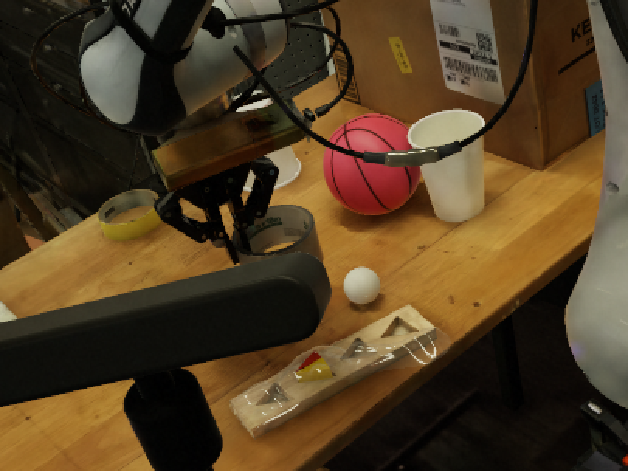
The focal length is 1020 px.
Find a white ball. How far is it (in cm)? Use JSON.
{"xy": [365, 292], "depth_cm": 109.3}
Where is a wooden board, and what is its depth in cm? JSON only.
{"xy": [411, 332], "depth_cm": 105.9}
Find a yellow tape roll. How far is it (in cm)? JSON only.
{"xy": [141, 223], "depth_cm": 130.2}
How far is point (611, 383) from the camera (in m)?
0.577
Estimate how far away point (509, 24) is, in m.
1.139
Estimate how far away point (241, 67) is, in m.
0.832
